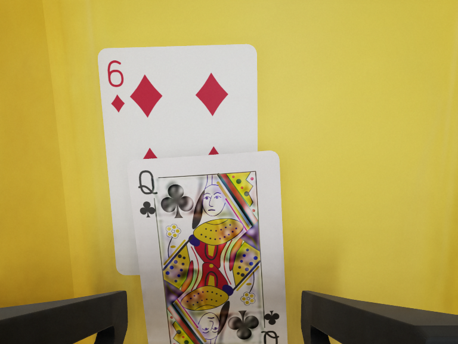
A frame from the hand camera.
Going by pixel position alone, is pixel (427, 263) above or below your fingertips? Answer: Above.
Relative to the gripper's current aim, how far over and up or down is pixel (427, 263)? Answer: Right 8.1 centimeters; up 1.4 centimeters.
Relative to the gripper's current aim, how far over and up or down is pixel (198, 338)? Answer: Left 0.7 centimeters; down 1.6 centimeters.
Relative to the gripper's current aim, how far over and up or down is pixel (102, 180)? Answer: Left 4.1 centimeters; up 4.6 centimeters.
